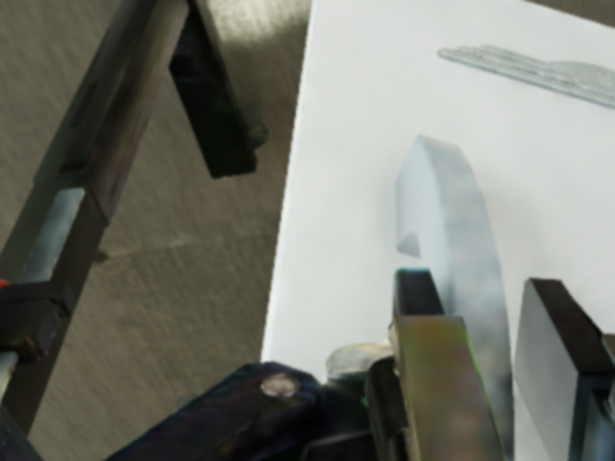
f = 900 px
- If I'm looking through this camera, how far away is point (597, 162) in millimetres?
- Its depth is about 275 mm.
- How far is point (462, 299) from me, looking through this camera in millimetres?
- Roughly 166 mm from the viewpoint.
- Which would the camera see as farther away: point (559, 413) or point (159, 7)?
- Point (159, 7).
